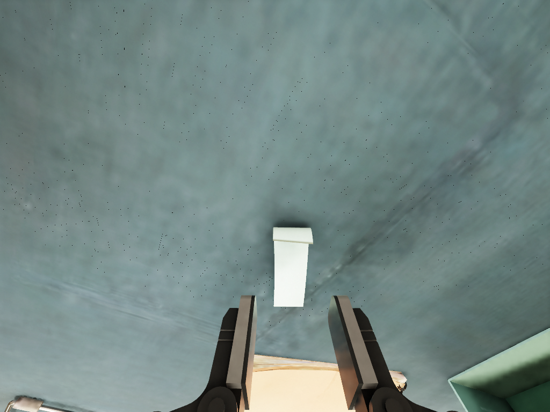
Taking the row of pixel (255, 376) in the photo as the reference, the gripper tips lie above it.
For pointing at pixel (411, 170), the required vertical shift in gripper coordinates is up.
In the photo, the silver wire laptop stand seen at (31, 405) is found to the left of the gripper.
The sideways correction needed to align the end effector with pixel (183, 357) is 8.4 cm left.
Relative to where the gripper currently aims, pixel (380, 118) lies 3.4 cm right and 8.4 cm up.
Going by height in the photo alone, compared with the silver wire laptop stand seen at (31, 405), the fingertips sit higher.
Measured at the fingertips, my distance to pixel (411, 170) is 8.8 cm.
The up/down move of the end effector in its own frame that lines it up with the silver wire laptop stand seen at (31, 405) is 17.9 cm down.
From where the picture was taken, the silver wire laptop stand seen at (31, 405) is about 22.3 cm away.
